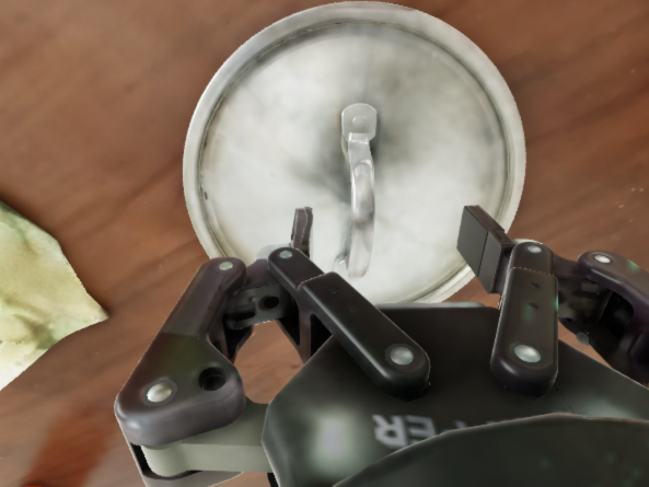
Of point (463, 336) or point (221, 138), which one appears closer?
point (463, 336)

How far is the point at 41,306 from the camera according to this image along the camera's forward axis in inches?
10.34

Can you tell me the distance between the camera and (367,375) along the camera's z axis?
0.266 ft

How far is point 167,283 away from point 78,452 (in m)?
0.240

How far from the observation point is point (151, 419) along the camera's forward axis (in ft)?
0.236

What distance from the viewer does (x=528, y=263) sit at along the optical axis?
0.378 ft

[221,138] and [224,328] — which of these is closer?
[224,328]

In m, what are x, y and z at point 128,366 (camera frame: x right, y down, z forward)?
(-0.168, 0.105, 0.324)

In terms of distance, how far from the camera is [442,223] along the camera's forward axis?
0.726ft

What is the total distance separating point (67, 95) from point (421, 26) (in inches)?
7.93

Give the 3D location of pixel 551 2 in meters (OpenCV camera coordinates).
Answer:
(0.123, -0.130, 0.203)

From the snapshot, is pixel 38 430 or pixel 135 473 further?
pixel 135 473

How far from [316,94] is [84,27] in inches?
5.30

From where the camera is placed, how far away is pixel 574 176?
0.250 meters

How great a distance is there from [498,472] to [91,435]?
1.441ft

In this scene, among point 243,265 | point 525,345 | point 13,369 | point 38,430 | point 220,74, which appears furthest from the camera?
point 38,430

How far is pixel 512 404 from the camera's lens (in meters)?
0.074

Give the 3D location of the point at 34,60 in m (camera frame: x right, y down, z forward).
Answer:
(-0.163, -0.102, 0.212)

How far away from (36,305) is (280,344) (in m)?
0.176

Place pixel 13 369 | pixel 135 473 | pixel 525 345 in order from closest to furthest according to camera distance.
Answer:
pixel 525 345
pixel 13 369
pixel 135 473

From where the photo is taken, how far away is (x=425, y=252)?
9.10 inches

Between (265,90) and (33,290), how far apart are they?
214mm

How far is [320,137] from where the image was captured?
0.636 ft
